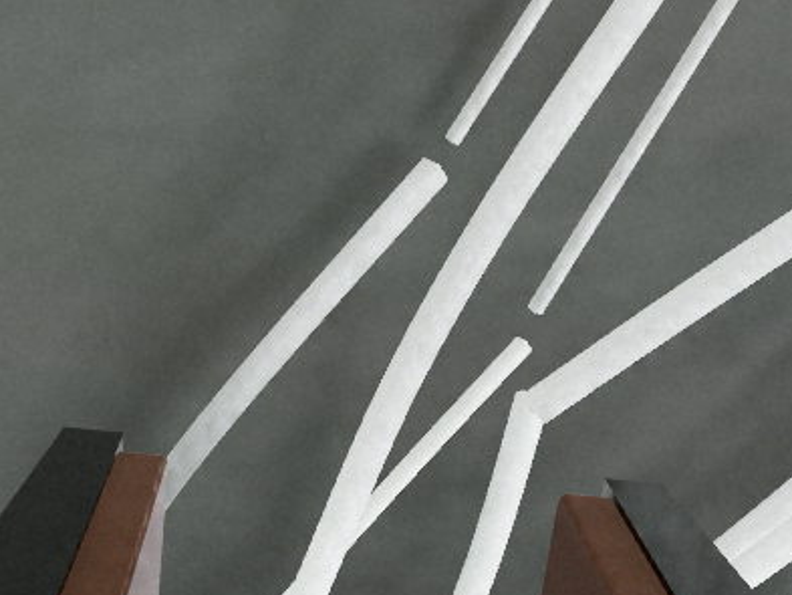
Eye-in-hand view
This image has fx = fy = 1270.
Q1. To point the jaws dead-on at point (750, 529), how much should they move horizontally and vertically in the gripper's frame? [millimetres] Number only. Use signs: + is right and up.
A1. (55, -31)

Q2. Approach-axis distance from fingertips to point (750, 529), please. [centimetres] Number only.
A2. 7.9

